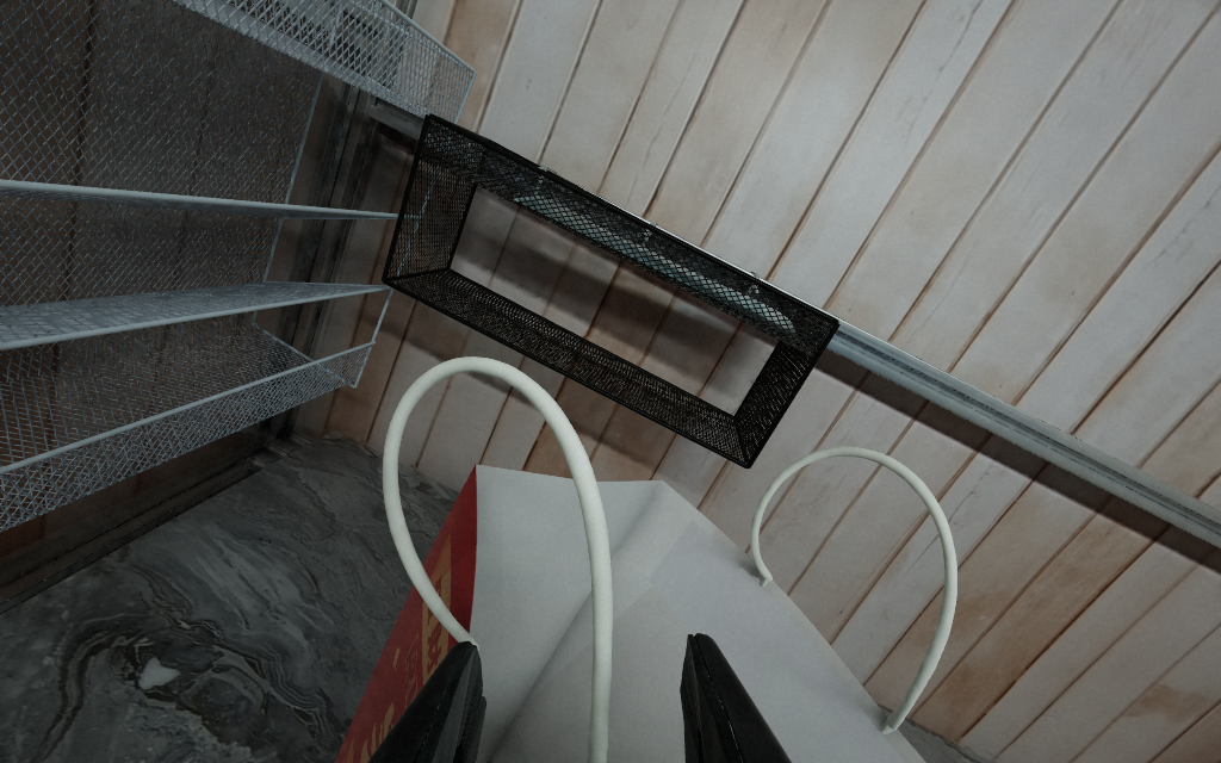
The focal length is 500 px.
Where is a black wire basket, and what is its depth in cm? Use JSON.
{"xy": [778, 355], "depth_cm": 45.2}
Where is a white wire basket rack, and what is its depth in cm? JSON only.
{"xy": [194, 303], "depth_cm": 31.2}
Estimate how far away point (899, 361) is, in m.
0.460
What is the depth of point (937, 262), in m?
0.480
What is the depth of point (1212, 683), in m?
0.550
